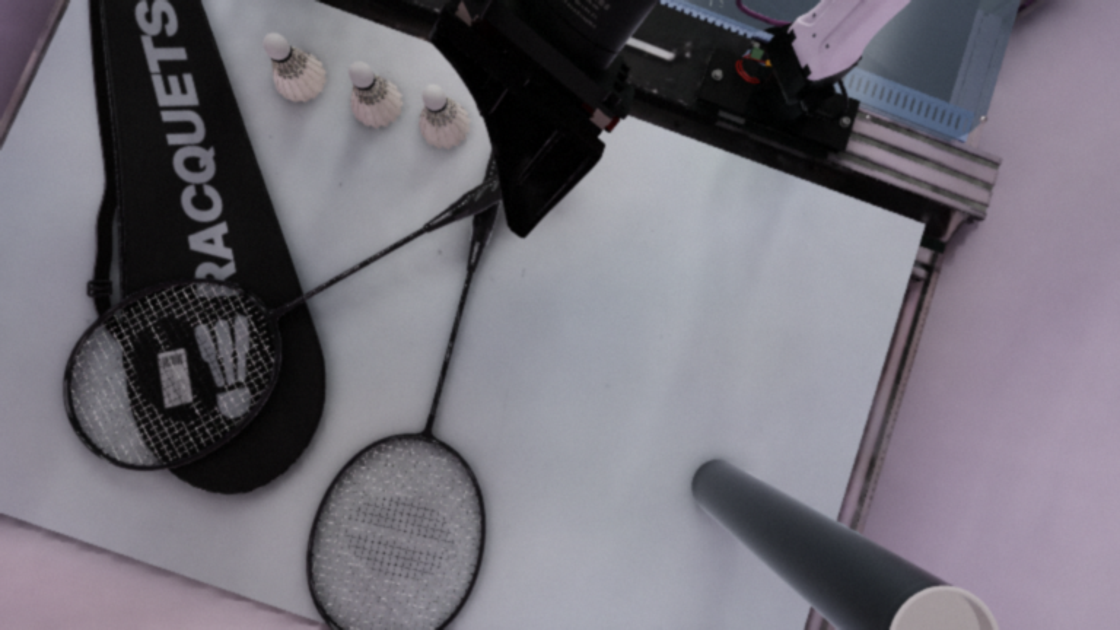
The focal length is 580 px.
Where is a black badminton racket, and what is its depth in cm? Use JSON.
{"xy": [468, 206], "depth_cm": 67.6}
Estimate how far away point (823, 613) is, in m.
0.417
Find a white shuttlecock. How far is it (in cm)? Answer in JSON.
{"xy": [365, 113], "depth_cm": 70.2}
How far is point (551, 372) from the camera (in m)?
0.722
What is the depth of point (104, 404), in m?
0.685
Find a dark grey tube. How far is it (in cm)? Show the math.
Pixel: (802, 540)
Opposite edges: (792, 587), (830, 517)
Span in the image = √((830 - 792)² + (587 - 517)²) = 80 px
Real span ≈ 6.4 cm
Distance = focal length · real span / span in the image = 580 · 6.4 / 80 = 46.4 cm
